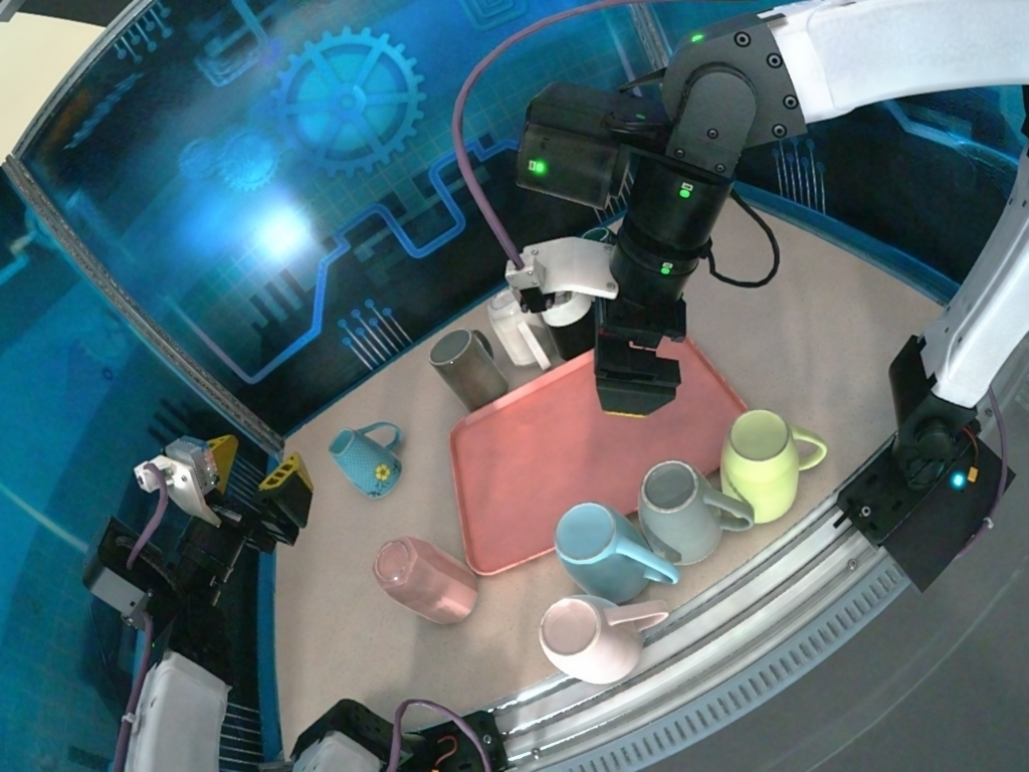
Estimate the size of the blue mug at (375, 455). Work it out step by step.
Real size ≈ 11.3 cm
Endpoints: (347, 427), (398, 478)
Size in pixels = sqrt((398 - 347)^2 + (478 - 427)^2) = 72 px
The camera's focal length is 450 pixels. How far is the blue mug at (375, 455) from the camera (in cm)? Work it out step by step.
Depth = focal length * real size / size in pixels = 450 * 11.3 / 72 = 70.6 cm
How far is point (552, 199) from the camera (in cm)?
88.2
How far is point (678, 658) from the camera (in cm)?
35.2
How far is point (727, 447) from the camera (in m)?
0.365
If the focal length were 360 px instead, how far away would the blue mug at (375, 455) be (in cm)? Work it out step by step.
Depth = focal length * real size / size in pixels = 360 * 11.3 / 72 = 56.5 cm
